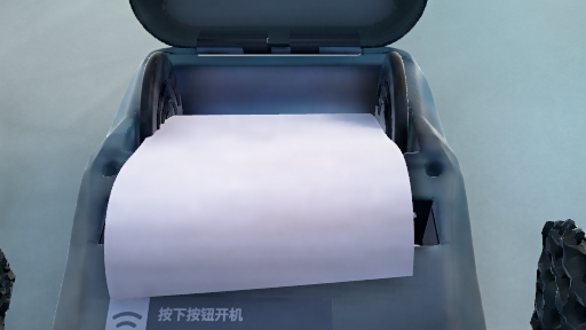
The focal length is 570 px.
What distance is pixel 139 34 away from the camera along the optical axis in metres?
0.240

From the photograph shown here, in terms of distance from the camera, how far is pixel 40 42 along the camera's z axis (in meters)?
0.236

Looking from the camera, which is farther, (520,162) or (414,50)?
(414,50)

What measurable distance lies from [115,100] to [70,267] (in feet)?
0.349

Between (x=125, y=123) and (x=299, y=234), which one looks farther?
(x=125, y=123)

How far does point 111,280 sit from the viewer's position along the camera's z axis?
0.343ft

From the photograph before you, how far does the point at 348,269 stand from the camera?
10.1 cm

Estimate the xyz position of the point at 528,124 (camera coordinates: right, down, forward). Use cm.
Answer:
(8.3, -1.4, 20.0)

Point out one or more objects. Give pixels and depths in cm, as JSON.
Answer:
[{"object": "white paper roll", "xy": [259, 190], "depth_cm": 10.5}]

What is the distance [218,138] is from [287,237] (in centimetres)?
4.0

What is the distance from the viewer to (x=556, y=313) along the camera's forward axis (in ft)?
0.297

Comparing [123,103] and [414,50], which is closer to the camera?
[123,103]

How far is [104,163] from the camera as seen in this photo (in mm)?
125

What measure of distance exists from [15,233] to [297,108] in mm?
92

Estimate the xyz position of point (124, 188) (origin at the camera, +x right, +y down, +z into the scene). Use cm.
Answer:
(-3.2, 0.4, 10.8)

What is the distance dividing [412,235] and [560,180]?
0.105 meters

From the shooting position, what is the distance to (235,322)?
105 mm

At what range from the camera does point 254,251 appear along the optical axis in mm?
102
